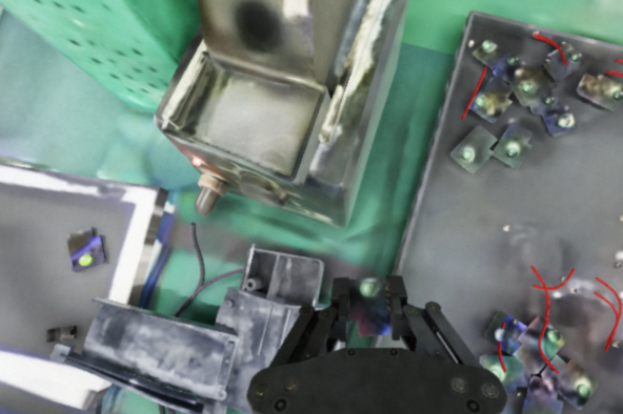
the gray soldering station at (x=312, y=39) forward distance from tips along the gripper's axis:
0.8 in
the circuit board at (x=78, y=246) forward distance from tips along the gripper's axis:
2.2 in
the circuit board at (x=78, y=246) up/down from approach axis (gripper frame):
0.5 in down
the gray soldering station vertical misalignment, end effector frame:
4.7 in up
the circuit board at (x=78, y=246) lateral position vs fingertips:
8.6 in left
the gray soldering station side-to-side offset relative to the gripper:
1.1 in left
